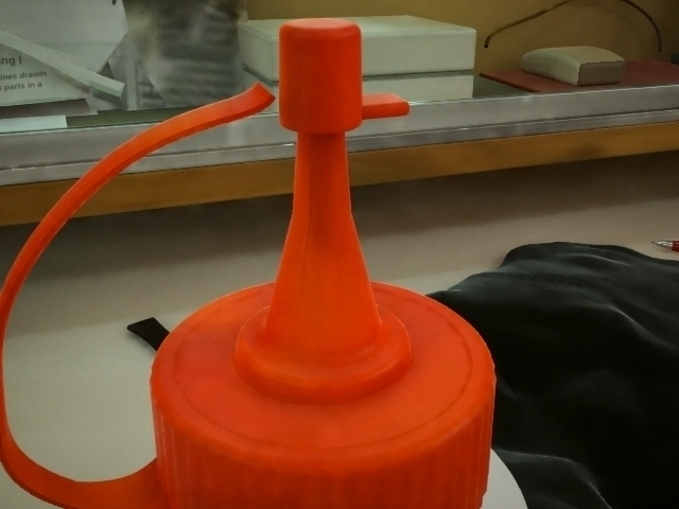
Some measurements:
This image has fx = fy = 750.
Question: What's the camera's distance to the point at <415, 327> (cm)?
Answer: Approximately 9.4cm.

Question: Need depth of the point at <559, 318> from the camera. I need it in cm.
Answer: Depth: 43.9cm.

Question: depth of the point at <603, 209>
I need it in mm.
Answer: 731mm, roughly.

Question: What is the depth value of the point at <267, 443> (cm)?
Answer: It's roughly 7.4cm from the lens.

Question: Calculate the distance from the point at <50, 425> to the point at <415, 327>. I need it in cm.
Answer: Best guess: 35.9cm.

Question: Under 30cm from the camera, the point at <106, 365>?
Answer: No.

